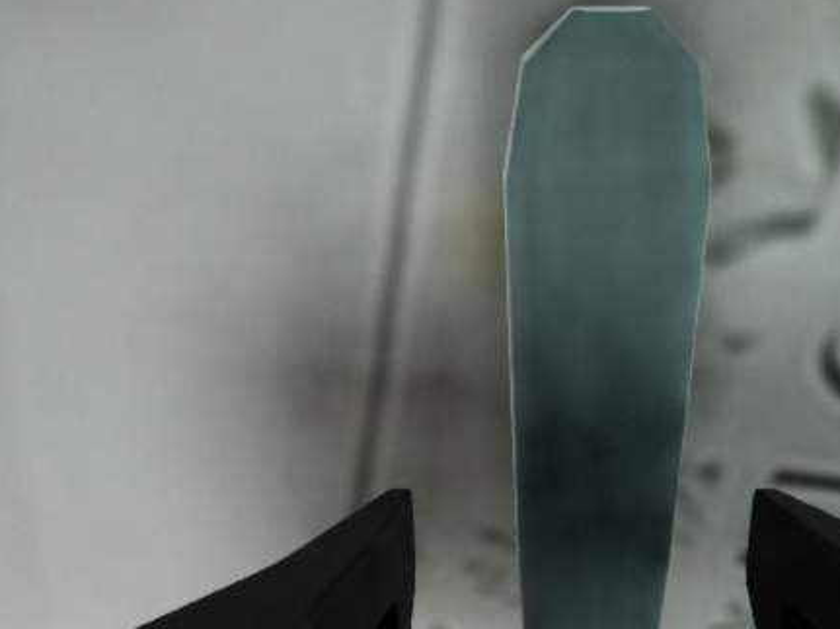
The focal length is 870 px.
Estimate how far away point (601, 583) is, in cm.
10.9
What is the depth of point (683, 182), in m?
0.088
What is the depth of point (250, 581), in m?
0.072
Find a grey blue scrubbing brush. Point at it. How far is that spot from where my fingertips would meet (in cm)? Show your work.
Where the fingertips would meet: pixel (581, 530), depth: about 11.3 cm
Grey blue scrubbing brush: pixel (622, 265), depth: about 9.2 cm
Forward = object depth - fingertip depth = 9.2 - 11.3 = -2.1 cm
Right of the fingertips: about 0.3 cm
Down from the fingertips: about -3.4 cm
Total distance = sqrt(forward^2 + right^2 + down^2) = sqrt((-2.1)^2 + 0.3^2 + (-3.4)^2) = 4.0 cm
